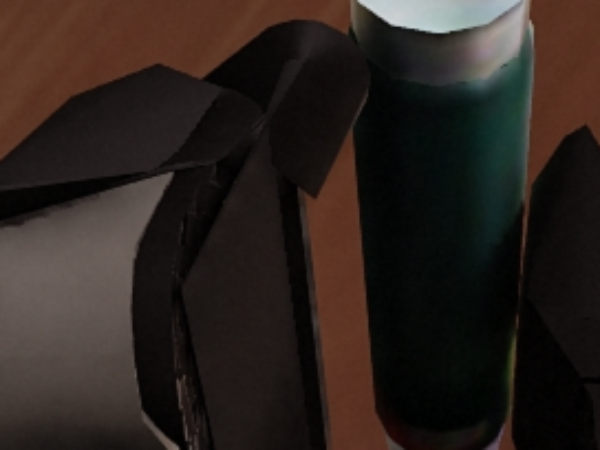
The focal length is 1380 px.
How far is the surface at x=285, y=409 away from the dark green spool seen at x=409, y=162? Answer in a sentence. Answer: They're about 2.3 centimetres apart.
Going by depth from the camera, is the surface at x=120, y=144 the nearer one relative to the dark green spool seen at x=409, y=162? Answer: Yep
If I'm looking through this camera, how far away is the surface at x=195, y=413? Answer in a sentence. Answer: I'd say 9.6 centimetres.
